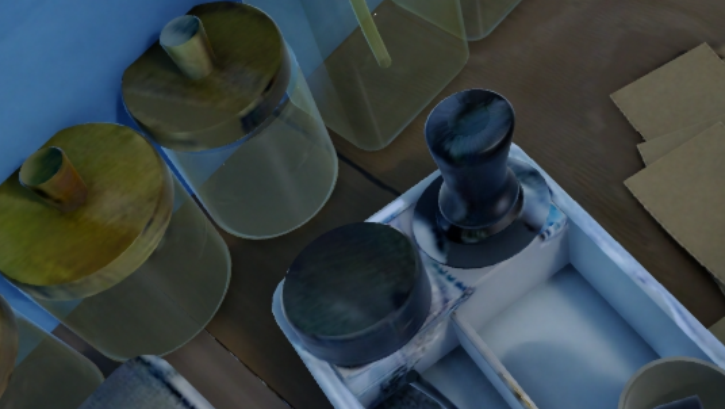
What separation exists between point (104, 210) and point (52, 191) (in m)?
0.03

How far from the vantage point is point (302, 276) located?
0.39m

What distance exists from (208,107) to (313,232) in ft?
0.36

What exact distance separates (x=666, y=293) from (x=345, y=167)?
208 mm

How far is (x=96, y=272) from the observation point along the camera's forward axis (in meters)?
0.38

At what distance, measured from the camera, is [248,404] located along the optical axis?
451mm

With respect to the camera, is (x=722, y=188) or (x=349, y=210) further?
(x=349, y=210)

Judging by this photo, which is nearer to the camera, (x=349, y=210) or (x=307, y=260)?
(x=307, y=260)

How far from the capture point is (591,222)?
15.74 inches

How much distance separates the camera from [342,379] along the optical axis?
1.280 ft

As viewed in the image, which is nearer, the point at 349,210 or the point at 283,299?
the point at 283,299

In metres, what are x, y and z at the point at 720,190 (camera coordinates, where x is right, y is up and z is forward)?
(0.186, 0.007, 0.446)

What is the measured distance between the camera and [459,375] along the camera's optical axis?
1.405 feet

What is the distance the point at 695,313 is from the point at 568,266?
65 millimetres

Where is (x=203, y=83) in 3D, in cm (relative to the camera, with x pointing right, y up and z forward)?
(-7.9, 6.0, 42.8)

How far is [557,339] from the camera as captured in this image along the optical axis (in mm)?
427

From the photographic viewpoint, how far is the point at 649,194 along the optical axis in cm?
45.9
